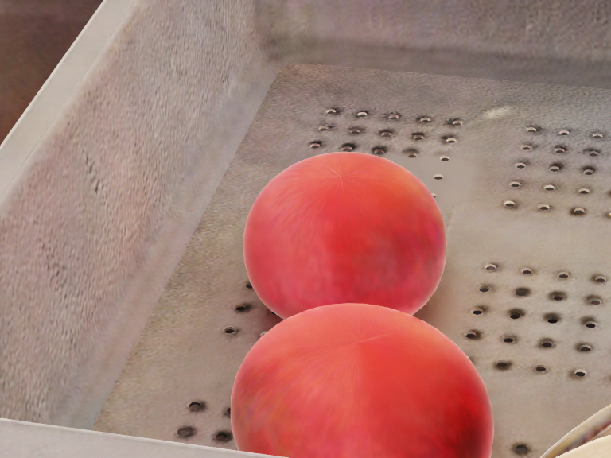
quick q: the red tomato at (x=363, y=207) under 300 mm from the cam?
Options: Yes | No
No
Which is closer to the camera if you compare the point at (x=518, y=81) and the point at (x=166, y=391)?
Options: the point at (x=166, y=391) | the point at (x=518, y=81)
the point at (x=166, y=391)
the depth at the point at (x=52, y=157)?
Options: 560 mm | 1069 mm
560 mm
